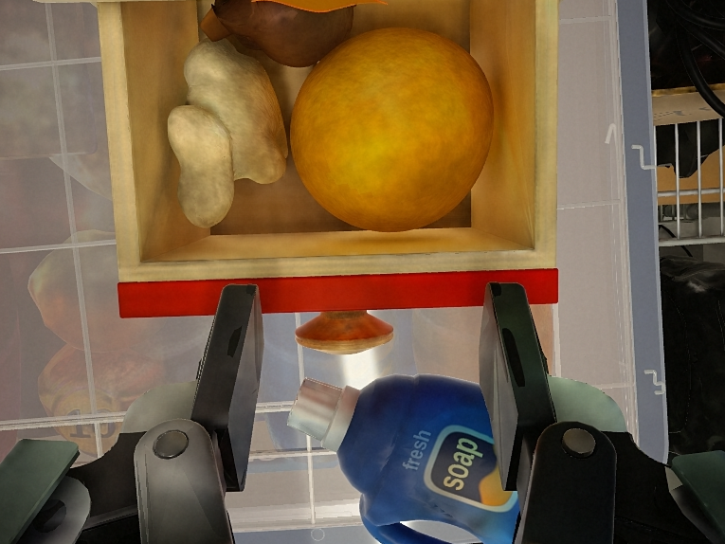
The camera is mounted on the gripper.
deeper object, the orange fruit seen at <371, 127> vs the spot at pixel <722, 533>	the orange fruit seen at <371, 127>
direct distance the spot at pixel <420, 79>–the orange fruit seen at <371, 127>	0.02 m
camera proximity the spot at pixel <381, 389> vs the spot at pixel <335, 85>	the spot at pixel <335, 85>
the spot at pixel <455, 439> camera range	0.23 m
